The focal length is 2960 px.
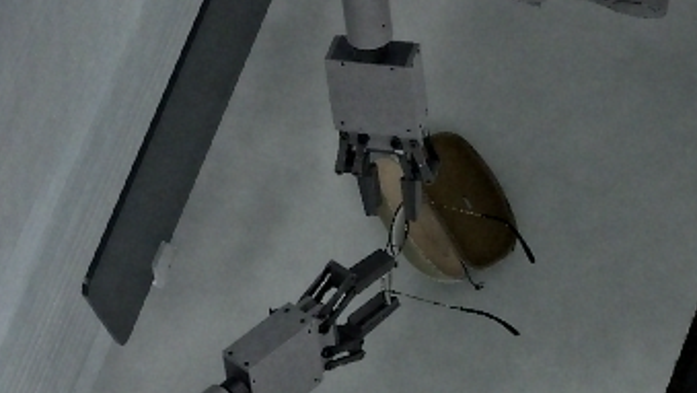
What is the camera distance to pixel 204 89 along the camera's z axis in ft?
10.754

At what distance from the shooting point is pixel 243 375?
115.72 inches

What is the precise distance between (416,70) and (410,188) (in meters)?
0.154

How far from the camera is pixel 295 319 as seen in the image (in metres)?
2.970

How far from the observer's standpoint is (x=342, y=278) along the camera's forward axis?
9.830 ft

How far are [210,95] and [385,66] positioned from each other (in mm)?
419

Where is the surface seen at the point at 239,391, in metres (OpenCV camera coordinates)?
(-0.108, 0.194, 2.944)

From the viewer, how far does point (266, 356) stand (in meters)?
2.935

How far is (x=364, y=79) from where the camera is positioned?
2958 mm

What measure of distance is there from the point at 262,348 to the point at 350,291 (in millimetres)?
118

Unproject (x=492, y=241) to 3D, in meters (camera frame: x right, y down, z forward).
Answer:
(0.162, 0.051, 3.327)

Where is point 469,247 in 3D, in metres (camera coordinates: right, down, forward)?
(0.136, 0.058, 3.327)

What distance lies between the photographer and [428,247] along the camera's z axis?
3.320 metres

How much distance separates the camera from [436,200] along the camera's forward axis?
3347mm

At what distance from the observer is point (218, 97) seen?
3348 millimetres
